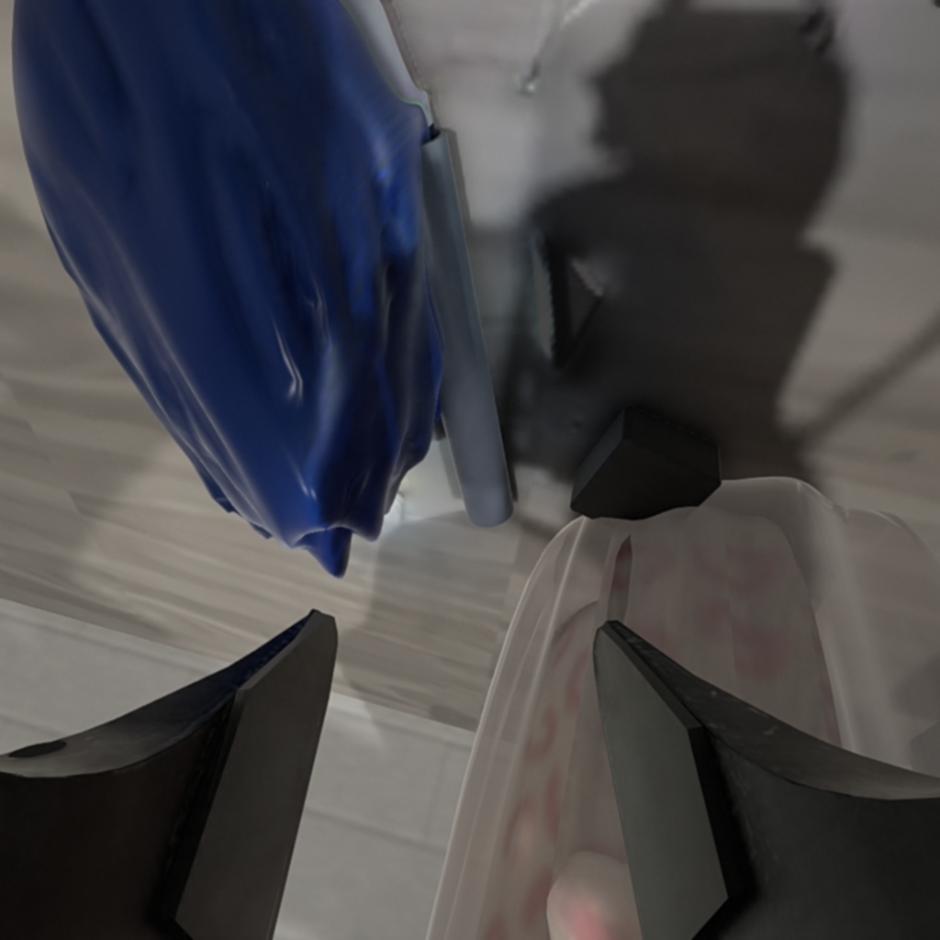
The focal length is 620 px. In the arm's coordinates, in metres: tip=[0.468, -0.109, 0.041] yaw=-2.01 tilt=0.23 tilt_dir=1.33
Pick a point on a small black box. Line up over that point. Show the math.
Small black box: pixel (656, 460)
Where the gripper would land: (550, 308)
Error right in the picture ≈ 0.052 m
Error up in the picture ≈ -0.046 m
Picture right, in the arm's axes = (cos(yaw), sin(yaw)) = (cos(-2.01), sin(-2.01)) = (-0.425, -0.905)
Picture up, in the arm's axes = (-sin(yaw), cos(yaw)) = (0.905, -0.425)
Move = error right · picture right + error up · picture up = 0.052 · (-0.425, -0.905) + (-0.046) · (0.905, -0.425) = (-0.064, -0.028) m
Target = tip + move = (0.468, -0.109) + (-0.064, -0.028) = (0.404, -0.137) m
Distance to move = √((-0.064)² + (-0.028)²) = 0.070 m
Lined up before the move (within 0.02 m)? 0.070 ≥ 0.02, so no
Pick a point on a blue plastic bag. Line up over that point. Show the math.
Blue plastic bag: pixel (315, 307)
Where the gripper would land: (550, 308)
Error right in the picture ≈ -0.047 m
Error up in the picture ≈ 0.048 m
Picture right, in the arm's axes = (cos(yaw), sin(yaw)) = (cos(-2.01), sin(-2.01)) = (-0.425, -0.905)
Picture up, in the arm's axes = (-sin(yaw), cos(yaw)) = (0.905, -0.425)
Move = error right · picture right + error up · picture up = -0.047 · (-0.425, -0.905) + 0.048 · (0.905, -0.425) = (0.063, 0.022) m
Target = tip + move = (0.468, -0.109) + (0.063, 0.022) = (0.531, -0.087) m
Distance to move = √(0.063² + 0.022²) = 0.067 m
Lined up before the move (within 0.02 m)? 0.067 ≥ 0.02, so no
